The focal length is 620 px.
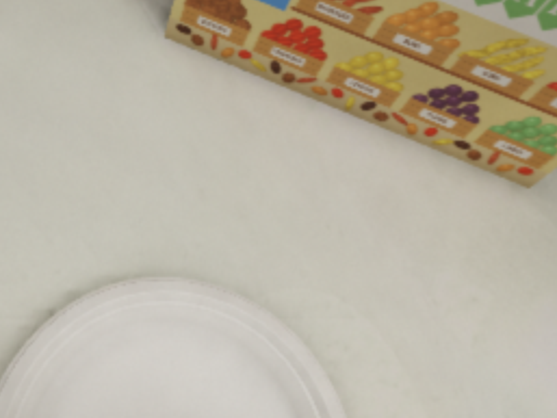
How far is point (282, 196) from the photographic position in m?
0.396

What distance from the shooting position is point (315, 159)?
1.377 ft

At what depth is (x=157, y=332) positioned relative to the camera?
322 millimetres

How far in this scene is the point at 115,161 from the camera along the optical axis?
36.6 centimetres

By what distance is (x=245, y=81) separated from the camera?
43.4 centimetres

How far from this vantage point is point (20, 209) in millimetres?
329

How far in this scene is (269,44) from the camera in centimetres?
41.3

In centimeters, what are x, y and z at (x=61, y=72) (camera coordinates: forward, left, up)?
(38.4, 14.5, 9.0)

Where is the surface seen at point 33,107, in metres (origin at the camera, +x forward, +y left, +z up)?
(0.364, 0.156, 0.064)

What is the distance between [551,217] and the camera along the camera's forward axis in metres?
0.464

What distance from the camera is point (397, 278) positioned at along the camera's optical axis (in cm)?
39.5
